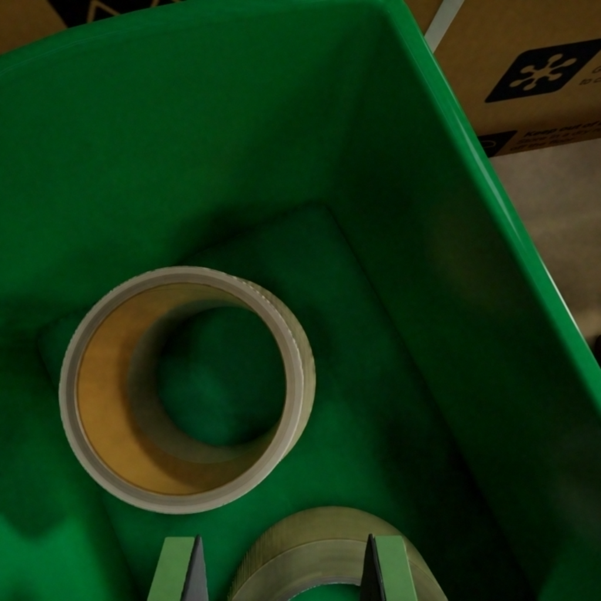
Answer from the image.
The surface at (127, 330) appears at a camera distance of 20.0 cm.
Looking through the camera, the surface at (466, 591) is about 25.5 cm away.
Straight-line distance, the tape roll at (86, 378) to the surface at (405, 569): 12.7 cm.
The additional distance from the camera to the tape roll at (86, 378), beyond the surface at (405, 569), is 6.7 cm.
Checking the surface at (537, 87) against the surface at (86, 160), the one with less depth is the surface at (86, 160).
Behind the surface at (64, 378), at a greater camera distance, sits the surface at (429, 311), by 4.0 cm.
